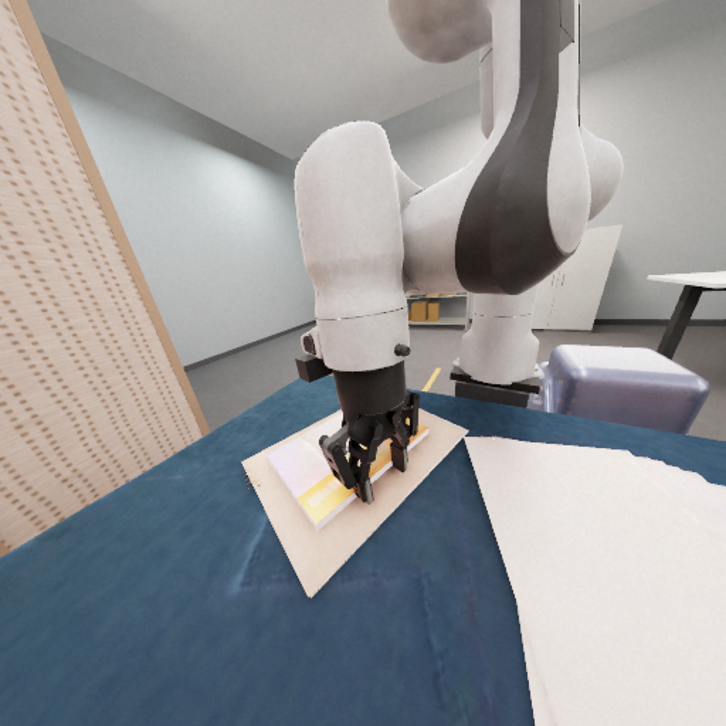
### Which one is deeper in the image, pixel (346, 331) or the beige notebook at (312, 545)? Return JSON.
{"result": "beige notebook at (312, 545)"}

### Say how much deeper pixel (532, 338) sits than pixel (478, 712). Answer in centimetres. Return JSON.
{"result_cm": 31.7}

### Tell me the distance between pixel (390, 549) and the beige notebook at (312, 545). Answer in centimetres. Return JSON.
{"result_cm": 8.0}

### Which of pixel (638, 482) or pixel (390, 549) is the shorter distance from the camera? Return JSON.
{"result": "pixel (390, 549)"}

### How far is pixel (352, 654) from me, looking through this camera in centimetres? Return JSON.
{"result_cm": 16.4}

### Need depth of pixel (427, 424) from the camera. Answer in centimetres. Return JSON.
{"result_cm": 38.6}

